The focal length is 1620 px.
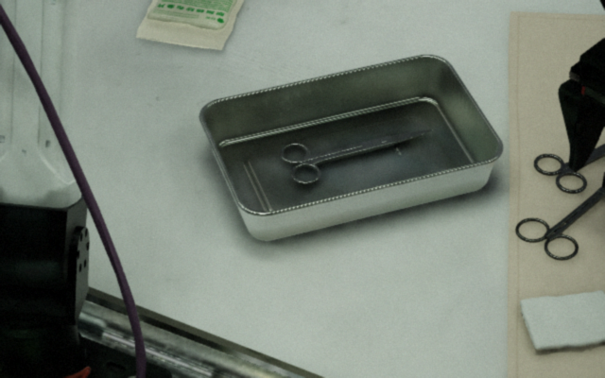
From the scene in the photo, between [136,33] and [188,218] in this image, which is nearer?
[188,218]

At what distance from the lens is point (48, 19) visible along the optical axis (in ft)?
3.768

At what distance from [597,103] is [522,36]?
0.291 metres

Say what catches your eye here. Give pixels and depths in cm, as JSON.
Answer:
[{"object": "silver metal tray", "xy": [467, 135], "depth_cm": 144.9}, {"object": "metal scissors", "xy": [565, 171], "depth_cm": 142.3}]

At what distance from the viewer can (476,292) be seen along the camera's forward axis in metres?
1.324

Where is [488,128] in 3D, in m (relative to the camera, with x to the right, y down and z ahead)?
(0.161, -0.053, 1.409)

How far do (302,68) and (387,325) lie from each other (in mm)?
339

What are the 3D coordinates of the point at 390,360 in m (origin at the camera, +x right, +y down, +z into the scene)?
(0.069, 0.134, 1.270)

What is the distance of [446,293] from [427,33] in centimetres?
35.0

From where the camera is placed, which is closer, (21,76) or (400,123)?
(21,76)

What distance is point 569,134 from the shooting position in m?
1.333

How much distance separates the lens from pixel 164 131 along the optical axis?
1476mm

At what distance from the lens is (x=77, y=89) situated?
152.3 centimetres

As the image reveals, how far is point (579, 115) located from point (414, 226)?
0.564ft

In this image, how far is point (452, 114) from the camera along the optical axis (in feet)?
4.837

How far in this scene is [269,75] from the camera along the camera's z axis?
1.536m

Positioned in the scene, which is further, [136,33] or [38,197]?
[136,33]

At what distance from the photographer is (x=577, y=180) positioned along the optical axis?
1.419m
